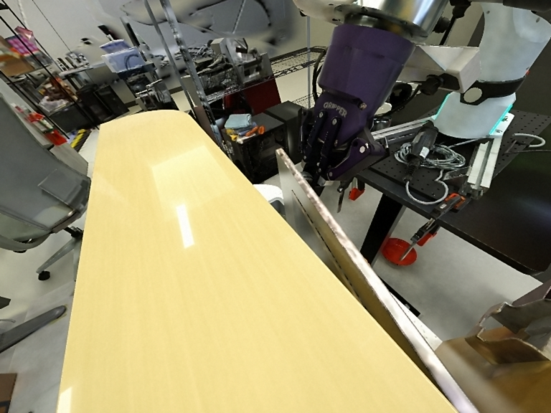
camera distance difference the folded cloths @ <237, 125> vs the spot at pixel <454, 67>: 116.0 cm.
real distance the folded cloths @ <237, 125> to the grey cable @ <435, 146>: 114.9 cm.
the spot at pixel <454, 67> to the spot at pixel <351, 221> dist: 121.0 cm.
3D distance between the spot at pixel <450, 162> and the spot at pixel <291, 297>: 65.1 cm.
lens-to-grey cable @ <435, 146> distance: 57.0 cm.
true distance the spot at pixel <292, 406> to the spot at pixel <204, 282>: 7.7 cm.
